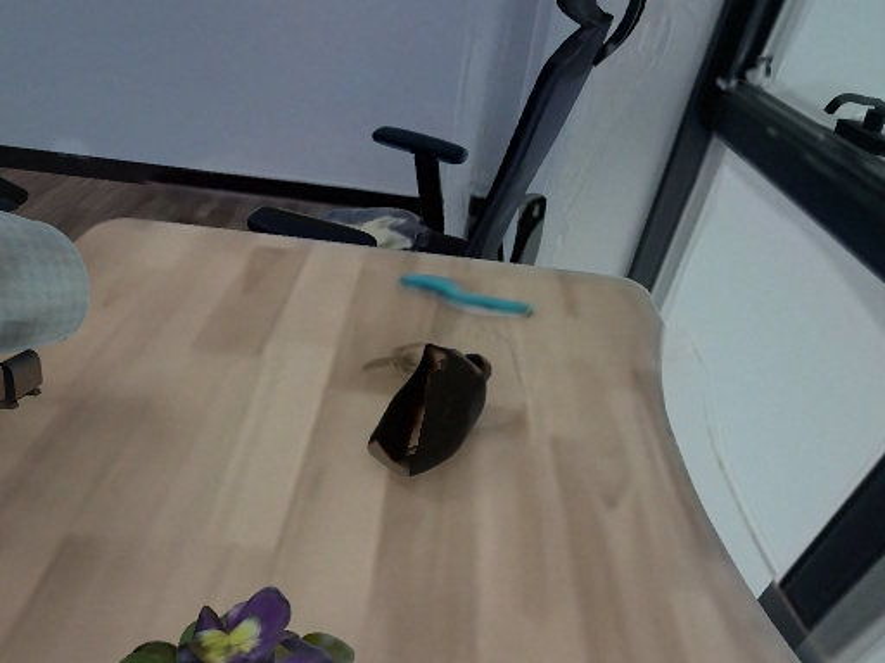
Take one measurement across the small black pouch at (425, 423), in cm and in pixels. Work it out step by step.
Real size ≈ 11.8 cm
Endpoints: (408, 476), (451, 348)
Size in the image = √((451 - 408)² + (476 - 348)²) = 135 px
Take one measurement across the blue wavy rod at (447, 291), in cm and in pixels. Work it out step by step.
Real size ≈ 17.4 cm
Endpoints: (402, 276), (525, 317)
Size in the image = √((525 - 402)² + (317 - 276)²) = 130 px
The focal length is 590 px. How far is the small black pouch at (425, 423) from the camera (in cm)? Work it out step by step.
Distance from the camera = focal length × real size / size in the image = 590 × 11.8 / 135 = 51.6 cm
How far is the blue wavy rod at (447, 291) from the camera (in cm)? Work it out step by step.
Distance from the camera = focal length × real size / size in the image = 590 × 17.4 / 130 = 79.0 cm
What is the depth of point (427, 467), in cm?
52.5
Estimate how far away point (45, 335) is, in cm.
47.5
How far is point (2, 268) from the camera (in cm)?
43.4
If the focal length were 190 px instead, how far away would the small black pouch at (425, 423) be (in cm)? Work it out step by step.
Distance from the camera = focal length × real size / size in the image = 190 × 11.8 / 135 = 16.6 cm
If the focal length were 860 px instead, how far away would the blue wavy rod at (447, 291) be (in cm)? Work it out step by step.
Distance from the camera = focal length × real size / size in the image = 860 × 17.4 / 130 = 115.1 cm
